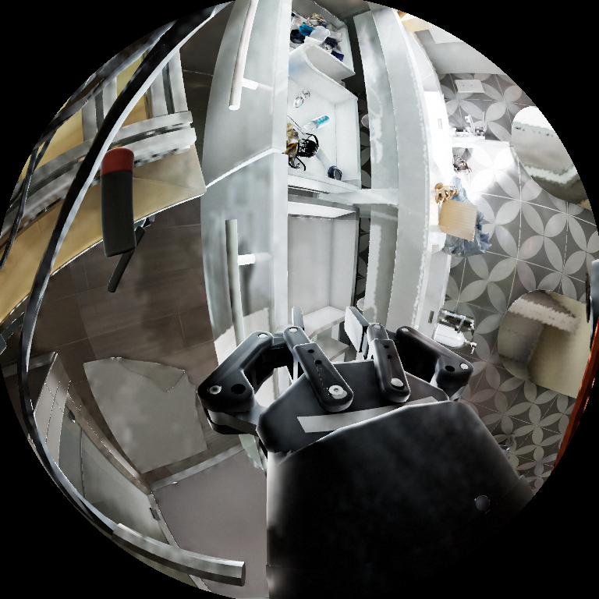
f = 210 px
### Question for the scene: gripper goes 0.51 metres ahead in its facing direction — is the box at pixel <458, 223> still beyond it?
No

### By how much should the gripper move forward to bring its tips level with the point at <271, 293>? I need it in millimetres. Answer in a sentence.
The gripper's remaining advance to be level with the point at <271, 293> is 55 millimetres.

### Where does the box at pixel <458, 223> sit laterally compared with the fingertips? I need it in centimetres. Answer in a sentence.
The horizontal offset in the image from the tool tip to the box at pixel <458, 223> is 35.1 centimetres right.

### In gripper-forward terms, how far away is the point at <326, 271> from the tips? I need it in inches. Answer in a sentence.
The along-axis distance from the fingertips to the point at <326, 271> works out to 16.0 inches.

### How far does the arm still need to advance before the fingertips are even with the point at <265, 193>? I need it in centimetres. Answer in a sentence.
Counting only the direction the gripper points, the point at <265, 193> is ahead of the jaw tips by 6.3 centimetres.

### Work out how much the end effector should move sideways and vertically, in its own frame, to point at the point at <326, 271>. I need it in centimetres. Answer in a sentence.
To center the point at <326, 271> on the tool axis, the gripper moves 8.0 centimetres right and 5.1 centimetres down.

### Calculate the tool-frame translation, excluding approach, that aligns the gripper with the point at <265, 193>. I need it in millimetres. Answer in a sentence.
In the gripper's frame, pointing the fingers straight at the point at <265, 193> calls for a shift of 50 millimetres left and 107 millimetres up.

